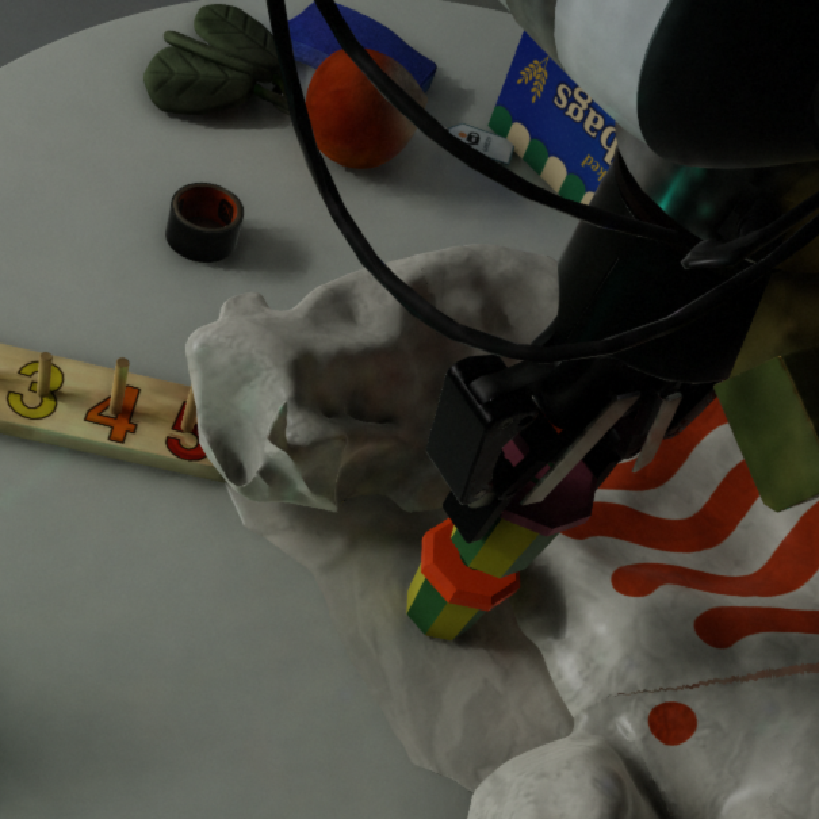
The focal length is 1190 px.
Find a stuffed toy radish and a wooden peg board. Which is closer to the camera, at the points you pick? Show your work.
Stuffed toy radish: pixel (195, 90), depth ≈ 82.3 cm
Wooden peg board: pixel (26, 402), depth ≈ 64.8 cm
Depths: 64.8 < 82.3
Closer to the camera: wooden peg board
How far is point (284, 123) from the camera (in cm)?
84.6
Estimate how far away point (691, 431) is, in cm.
68.7
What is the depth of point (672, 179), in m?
0.337
